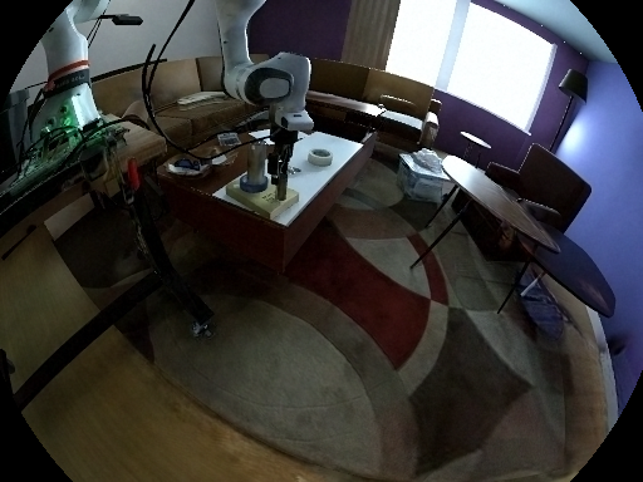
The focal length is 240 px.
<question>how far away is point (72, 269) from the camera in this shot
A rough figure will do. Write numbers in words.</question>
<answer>Seventy-nine centimetres</answer>
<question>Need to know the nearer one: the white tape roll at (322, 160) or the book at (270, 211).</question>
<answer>The book</answer>
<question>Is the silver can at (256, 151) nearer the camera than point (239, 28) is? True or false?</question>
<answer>False</answer>
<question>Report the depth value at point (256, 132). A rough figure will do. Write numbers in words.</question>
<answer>One hundred twenty-one centimetres</answer>
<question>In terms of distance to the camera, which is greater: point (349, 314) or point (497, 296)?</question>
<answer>Point (497, 296)</answer>
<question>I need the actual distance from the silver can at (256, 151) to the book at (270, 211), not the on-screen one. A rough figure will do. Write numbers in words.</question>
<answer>Eighteen centimetres</answer>
